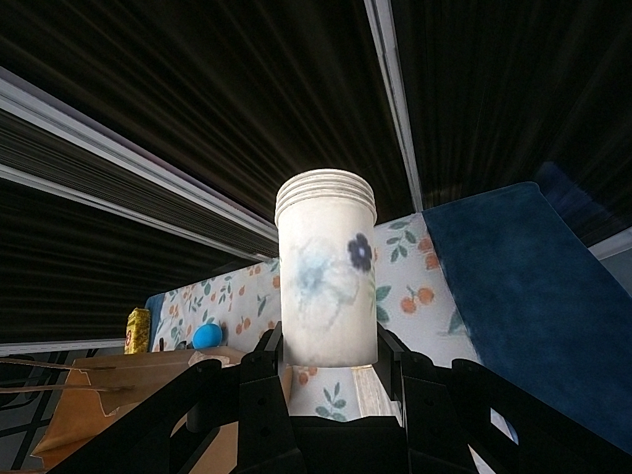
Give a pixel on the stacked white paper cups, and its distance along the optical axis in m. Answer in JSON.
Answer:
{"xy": [327, 284], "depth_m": 0.095}

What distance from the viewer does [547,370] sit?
0.691ft

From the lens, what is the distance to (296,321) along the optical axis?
0.313 ft

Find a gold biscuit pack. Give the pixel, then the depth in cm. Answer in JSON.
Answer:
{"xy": [139, 342], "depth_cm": 64.6}

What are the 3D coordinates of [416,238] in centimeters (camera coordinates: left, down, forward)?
(-16.8, 0.3, 32.5)

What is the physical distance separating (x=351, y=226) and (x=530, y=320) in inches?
11.12

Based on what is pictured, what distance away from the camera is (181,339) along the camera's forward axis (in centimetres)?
57.8

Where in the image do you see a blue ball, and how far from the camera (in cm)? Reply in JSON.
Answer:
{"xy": [207, 334], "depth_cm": 44.9}

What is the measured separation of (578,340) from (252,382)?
1.111 ft

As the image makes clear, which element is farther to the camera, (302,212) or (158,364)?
(158,364)

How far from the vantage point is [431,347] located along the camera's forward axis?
269mm

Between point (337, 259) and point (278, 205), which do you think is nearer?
point (337, 259)

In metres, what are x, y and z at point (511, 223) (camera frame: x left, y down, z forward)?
(-0.271, -0.019, 0.268)

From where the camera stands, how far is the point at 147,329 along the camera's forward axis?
27.11 inches

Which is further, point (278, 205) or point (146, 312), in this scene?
point (146, 312)

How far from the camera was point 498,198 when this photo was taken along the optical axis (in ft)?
0.939

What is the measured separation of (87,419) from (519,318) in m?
0.597

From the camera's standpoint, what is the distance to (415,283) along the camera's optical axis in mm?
304

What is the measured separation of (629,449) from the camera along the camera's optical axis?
0.173 meters

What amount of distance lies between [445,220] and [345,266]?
0.291m
